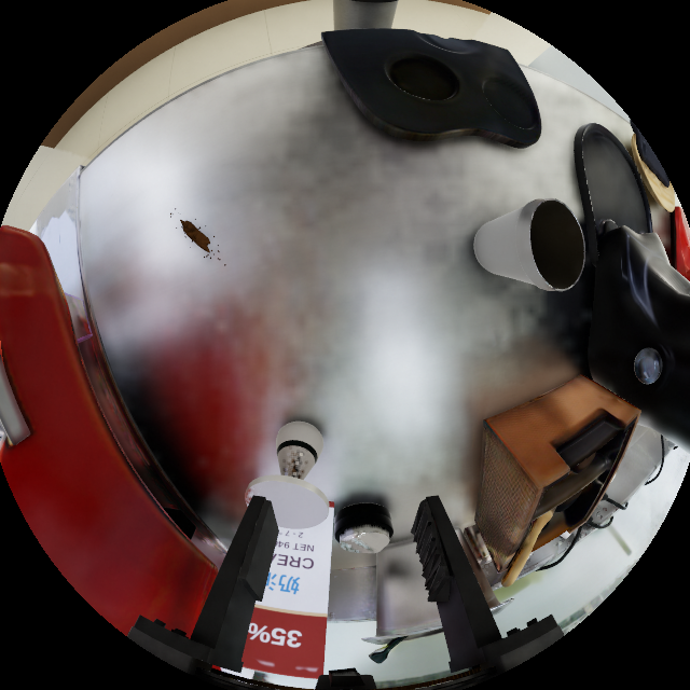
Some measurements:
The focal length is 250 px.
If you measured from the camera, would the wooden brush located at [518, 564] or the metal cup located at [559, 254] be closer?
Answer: metal cup
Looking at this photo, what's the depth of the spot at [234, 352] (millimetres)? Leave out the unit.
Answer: 196
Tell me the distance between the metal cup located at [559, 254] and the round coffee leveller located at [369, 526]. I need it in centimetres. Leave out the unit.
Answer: 30.4
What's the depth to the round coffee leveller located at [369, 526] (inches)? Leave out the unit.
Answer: 8.7
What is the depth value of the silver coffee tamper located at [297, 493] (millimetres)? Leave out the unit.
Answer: 135
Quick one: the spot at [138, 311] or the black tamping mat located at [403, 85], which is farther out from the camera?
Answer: spot at [138, 311]
